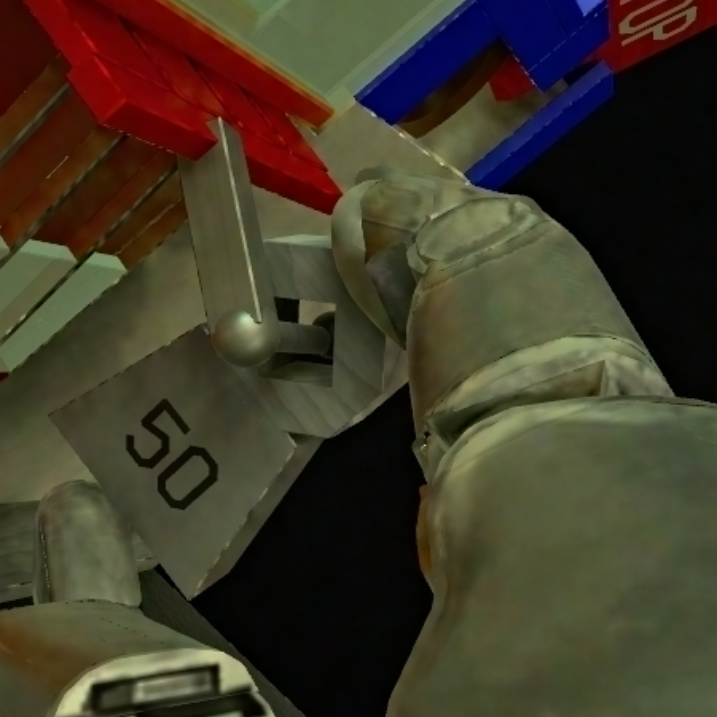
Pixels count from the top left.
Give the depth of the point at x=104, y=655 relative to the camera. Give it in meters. 0.070 m.
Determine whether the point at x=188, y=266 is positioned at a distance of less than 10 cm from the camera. No.
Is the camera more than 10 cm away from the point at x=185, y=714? No.
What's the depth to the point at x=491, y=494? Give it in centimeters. 6.9 cm.
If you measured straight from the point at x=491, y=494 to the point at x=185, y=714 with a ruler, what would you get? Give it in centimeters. 2.6 cm.
